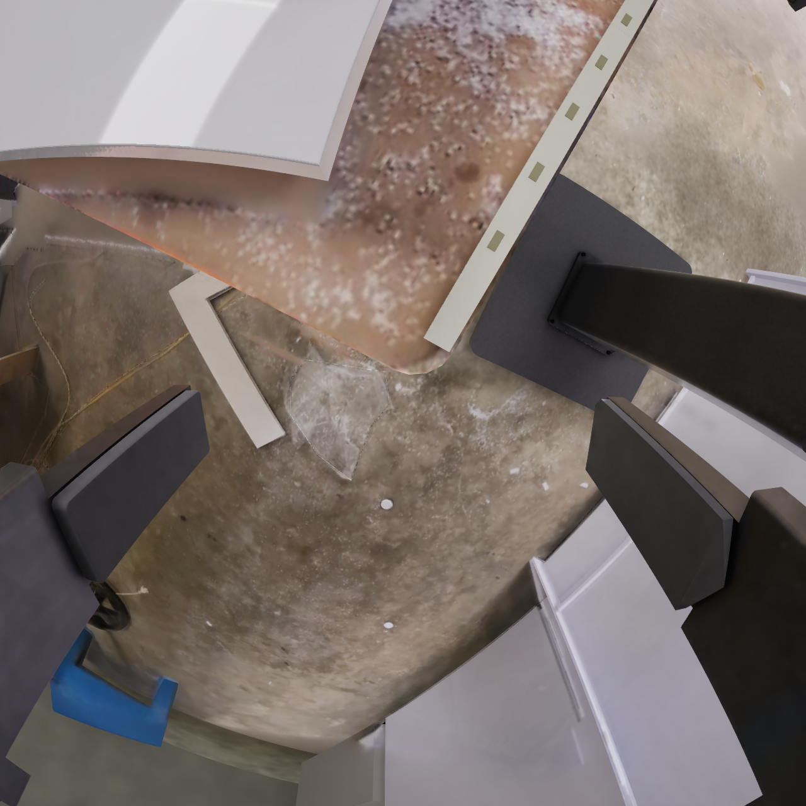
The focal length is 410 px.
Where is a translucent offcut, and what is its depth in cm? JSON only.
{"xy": [327, 415], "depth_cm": 102.8}
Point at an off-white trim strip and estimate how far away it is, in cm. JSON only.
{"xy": [578, 97], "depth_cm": 13.7}
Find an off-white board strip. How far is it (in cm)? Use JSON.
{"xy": [232, 384], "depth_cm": 96.1}
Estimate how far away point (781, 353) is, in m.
0.306
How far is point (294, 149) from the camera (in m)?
0.083
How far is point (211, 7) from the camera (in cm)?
6.7
